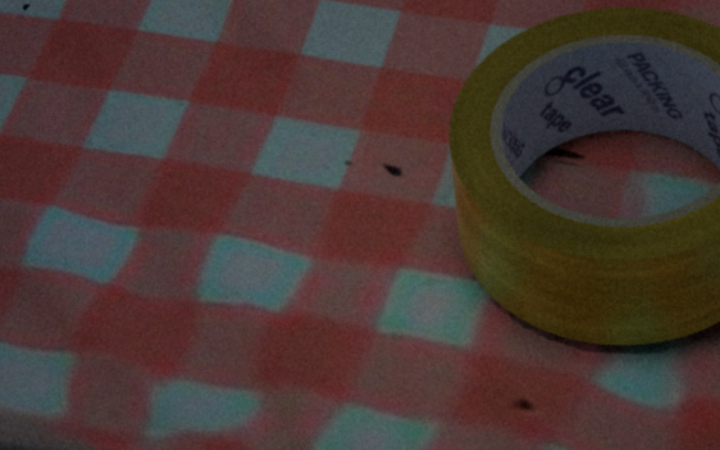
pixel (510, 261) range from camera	64.3 centimeters
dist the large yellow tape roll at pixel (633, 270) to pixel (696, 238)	2.1 centimeters
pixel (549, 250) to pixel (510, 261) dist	2.1 centimeters
